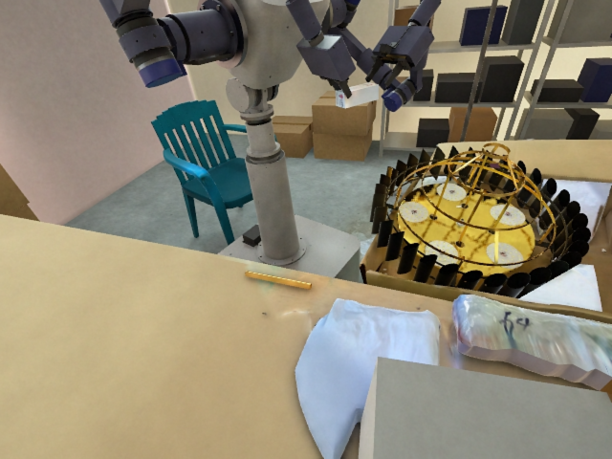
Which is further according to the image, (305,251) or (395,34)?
(305,251)

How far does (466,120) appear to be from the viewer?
2016 millimetres

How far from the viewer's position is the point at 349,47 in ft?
3.774

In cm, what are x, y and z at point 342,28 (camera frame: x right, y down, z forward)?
(14.4, -78.6, 118.2)

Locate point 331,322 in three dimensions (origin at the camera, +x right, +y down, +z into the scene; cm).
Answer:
(4.3, 15.9, 51.5)

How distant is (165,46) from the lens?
0.627m

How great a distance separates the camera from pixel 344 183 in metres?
2.601

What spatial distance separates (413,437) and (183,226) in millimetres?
2290

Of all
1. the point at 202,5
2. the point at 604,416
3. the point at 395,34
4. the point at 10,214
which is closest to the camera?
the point at 604,416

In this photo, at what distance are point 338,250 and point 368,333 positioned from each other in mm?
997

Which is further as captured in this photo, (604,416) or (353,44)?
(353,44)

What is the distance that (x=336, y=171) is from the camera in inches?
109.49

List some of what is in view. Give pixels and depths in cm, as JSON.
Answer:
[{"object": "teal chair", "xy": [223, 190], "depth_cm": 177.5}, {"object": "copper-orange tube", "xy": [280, 280], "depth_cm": 63.8}, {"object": "white small product box", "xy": [365, 95], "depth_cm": 84.4}]

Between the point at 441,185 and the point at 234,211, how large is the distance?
5.730 feet

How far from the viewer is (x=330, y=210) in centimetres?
228.7

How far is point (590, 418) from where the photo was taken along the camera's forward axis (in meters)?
0.252

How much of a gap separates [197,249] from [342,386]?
1817 mm

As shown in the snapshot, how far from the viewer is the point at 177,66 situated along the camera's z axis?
649 millimetres
